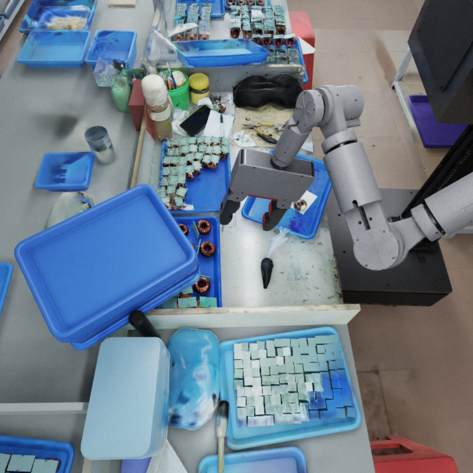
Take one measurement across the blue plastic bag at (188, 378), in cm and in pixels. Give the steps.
Actual span ≈ 11.9 cm
Endpoints: (170, 378), (220, 378)
Apparent span = 220 − 170 = 50 px
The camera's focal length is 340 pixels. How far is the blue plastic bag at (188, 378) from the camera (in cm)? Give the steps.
Distance = focal length × actual span / apparent span = 340 × 11.9 / 50 = 80.9 cm
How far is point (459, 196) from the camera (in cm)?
53.9
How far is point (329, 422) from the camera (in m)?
0.84
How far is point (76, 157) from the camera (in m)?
1.20
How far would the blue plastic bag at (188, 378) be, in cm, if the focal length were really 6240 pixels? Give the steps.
Distance = focal length × actual span / apparent span = 6240 × 11.9 / 50 = 1485.1 cm
